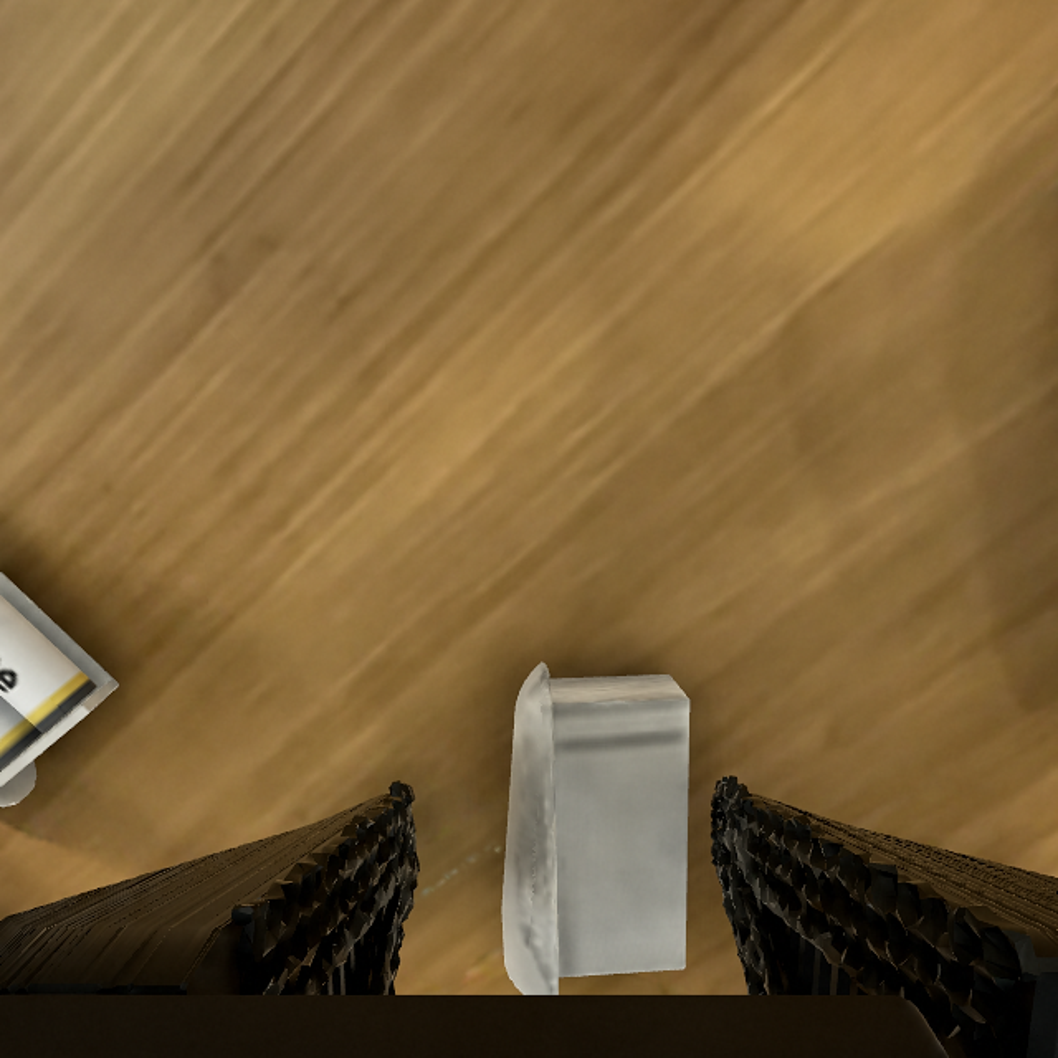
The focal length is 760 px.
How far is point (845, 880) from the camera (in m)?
0.081
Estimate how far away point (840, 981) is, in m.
0.091
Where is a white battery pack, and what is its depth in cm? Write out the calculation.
Pixel: (624, 792)
Opposite edges: (593, 975), (599, 677)
Size in the image = √((599 − 593)² + (975 − 677)²) = 298 px
Physical size ≈ 5.2 cm
Distance from the camera = focal length × physical size ÷ size in the image = 760 × 5.2 ÷ 298 = 13.3 cm
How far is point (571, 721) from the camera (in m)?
0.126
